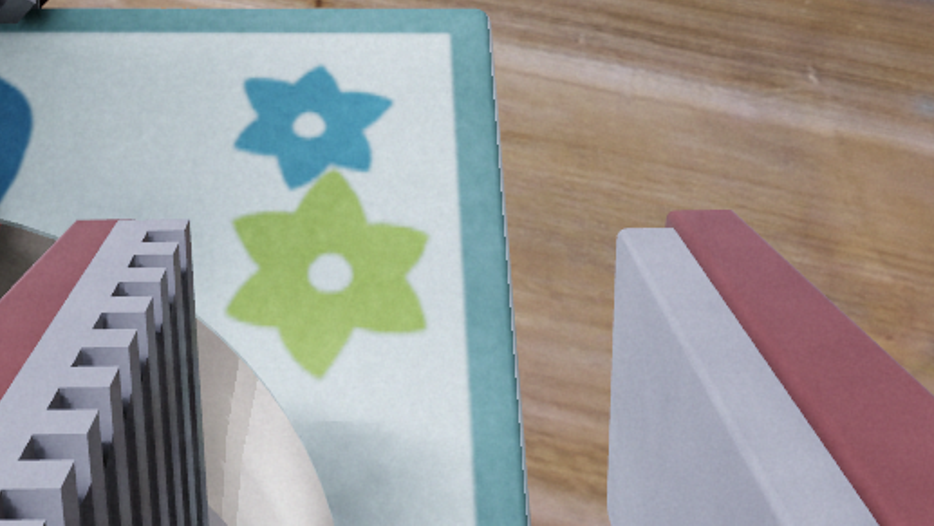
hand lined up w/ the spot at pixel (203, 181) to within 0.03 metres? Reply YES or NO.
Answer:
YES
hand lined up w/ the spot at pixel (322, 454) to within 0.025 metres? Reply YES or NO.
Answer:
YES
How far off is the spot at pixel (544, 508) from the hand's fingertips?
Answer:
roughly 0.325 metres
Robot self-check: advance 0.067 metres in gripper direction; still short of the spot at pixel (203, 181)? Reply YES or NO.
Answer:
NO
how far ahead along the gripper direction is the spot at pixel (322, 454)
Answer:
roughly 0.011 metres
